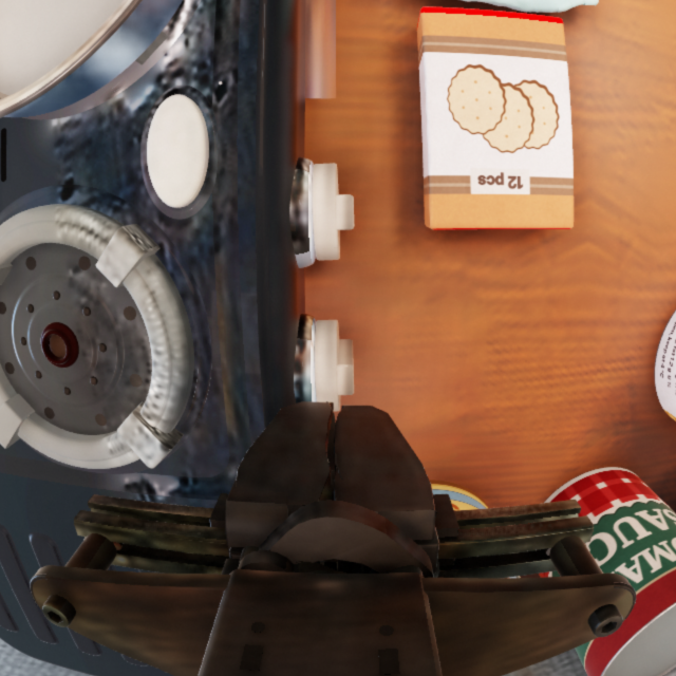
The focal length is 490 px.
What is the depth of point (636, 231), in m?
0.164
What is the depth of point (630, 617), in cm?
11.0
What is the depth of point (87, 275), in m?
0.124
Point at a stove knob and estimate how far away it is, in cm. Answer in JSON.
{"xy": [324, 194], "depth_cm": 13.1}
